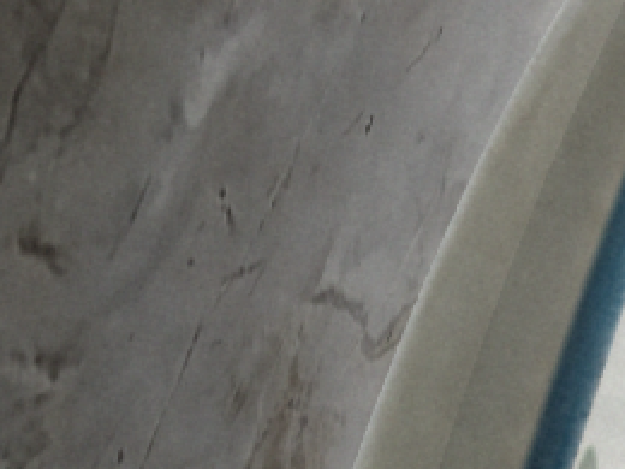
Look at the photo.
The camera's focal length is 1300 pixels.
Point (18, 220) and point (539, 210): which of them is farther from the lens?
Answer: point (18, 220)
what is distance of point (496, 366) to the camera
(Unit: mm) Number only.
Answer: 62
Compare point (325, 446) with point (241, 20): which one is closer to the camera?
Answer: point (241, 20)
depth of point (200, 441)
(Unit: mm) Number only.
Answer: 225
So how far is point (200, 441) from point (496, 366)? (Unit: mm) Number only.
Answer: 168
